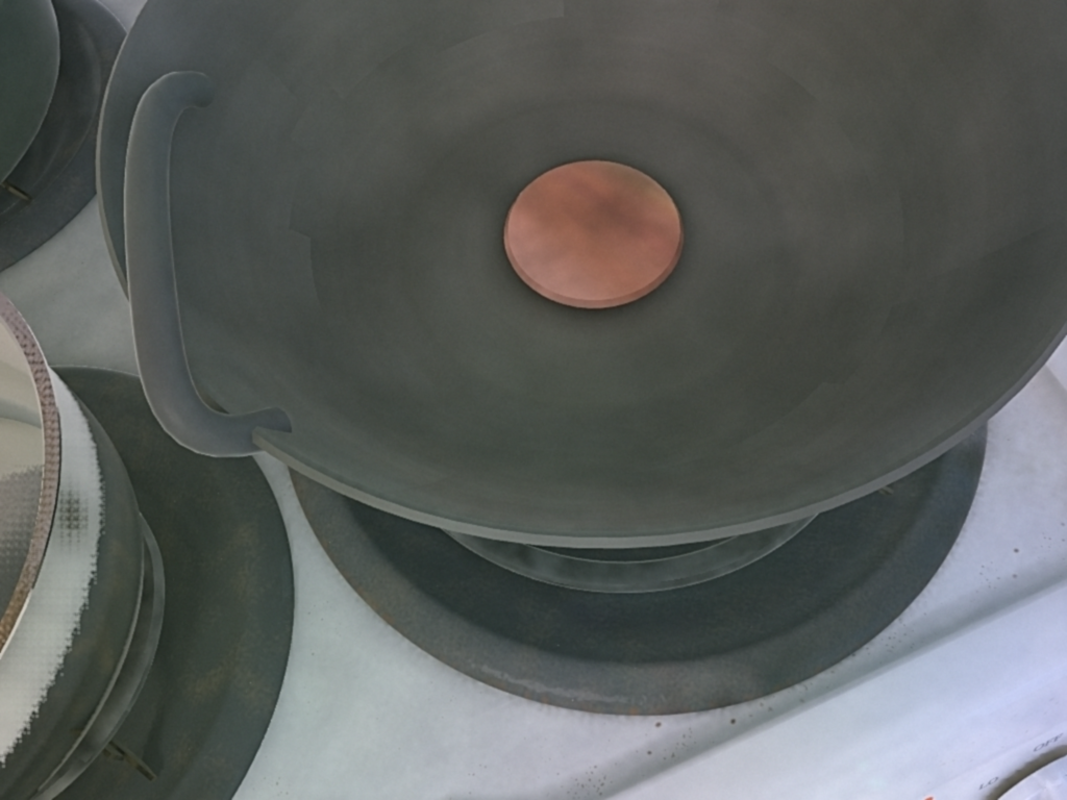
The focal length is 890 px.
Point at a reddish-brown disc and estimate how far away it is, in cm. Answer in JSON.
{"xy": [597, 260], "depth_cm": 29.7}
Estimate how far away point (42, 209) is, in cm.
34.3
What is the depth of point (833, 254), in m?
0.294
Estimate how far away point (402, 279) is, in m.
0.305
